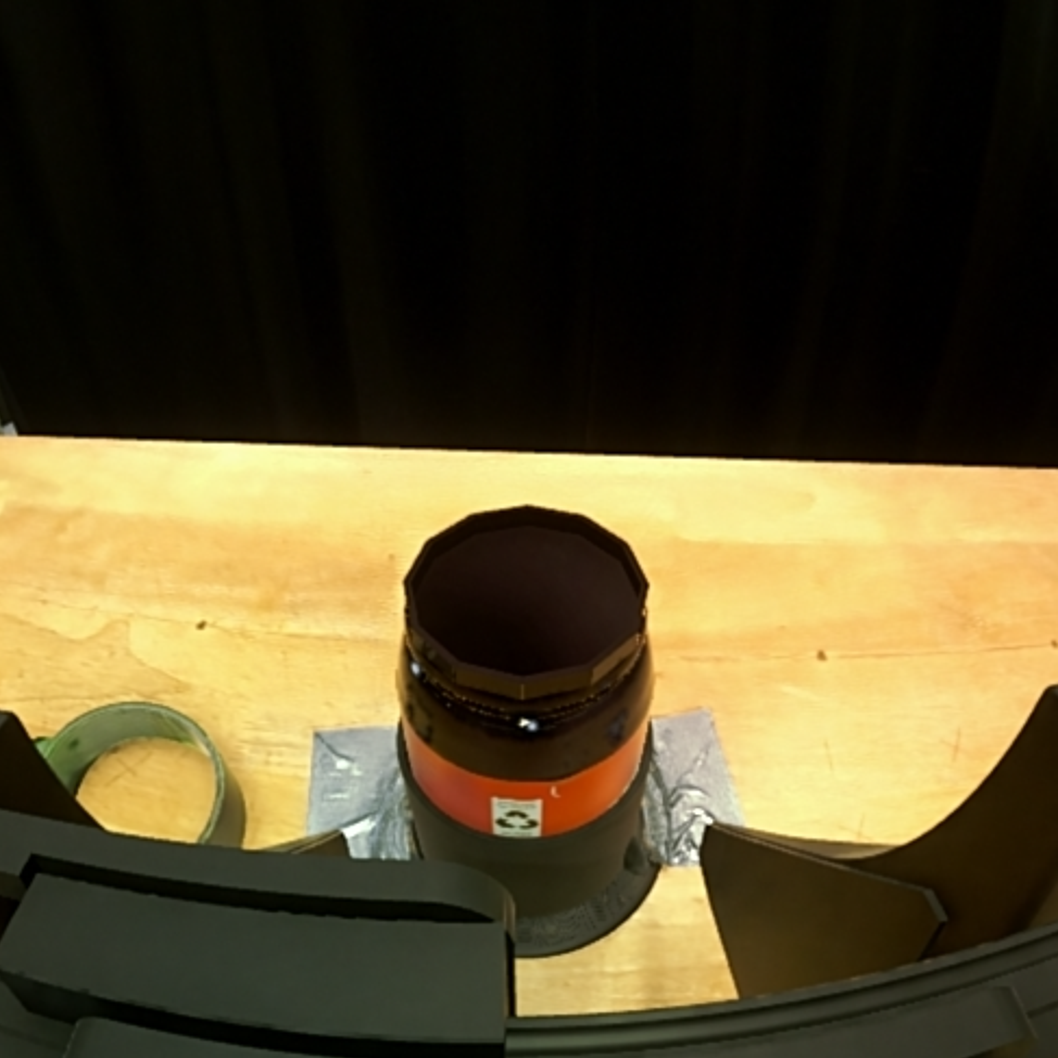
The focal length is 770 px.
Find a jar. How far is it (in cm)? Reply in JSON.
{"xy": [507, 635], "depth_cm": 18.0}
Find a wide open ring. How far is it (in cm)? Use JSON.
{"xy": [153, 720], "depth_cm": 28.3}
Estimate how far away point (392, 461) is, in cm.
45.3
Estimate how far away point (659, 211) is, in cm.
64.6
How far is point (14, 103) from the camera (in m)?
0.565
